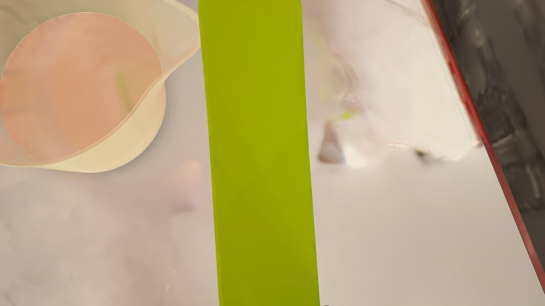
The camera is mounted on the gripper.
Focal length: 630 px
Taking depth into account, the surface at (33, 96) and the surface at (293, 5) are 14 inches apart.
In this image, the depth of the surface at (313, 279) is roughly 4 inches.
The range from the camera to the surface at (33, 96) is 17 inches.
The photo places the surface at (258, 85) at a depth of 5 inches.
